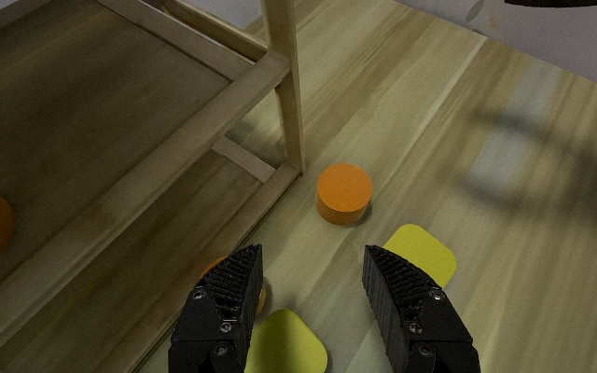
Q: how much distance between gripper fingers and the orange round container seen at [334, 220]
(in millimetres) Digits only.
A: 117
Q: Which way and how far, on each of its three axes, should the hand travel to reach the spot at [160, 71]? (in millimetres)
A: 103 left; 107 up; 66 forward
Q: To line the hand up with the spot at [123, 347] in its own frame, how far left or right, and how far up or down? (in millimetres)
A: 148 left; 100 down
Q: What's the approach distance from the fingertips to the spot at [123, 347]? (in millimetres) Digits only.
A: 29
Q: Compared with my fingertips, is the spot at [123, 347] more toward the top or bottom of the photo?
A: bottom
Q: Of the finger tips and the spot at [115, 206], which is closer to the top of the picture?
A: the spot at [115, 206]
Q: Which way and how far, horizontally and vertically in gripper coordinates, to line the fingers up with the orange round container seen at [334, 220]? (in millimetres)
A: 26 right; 28 down
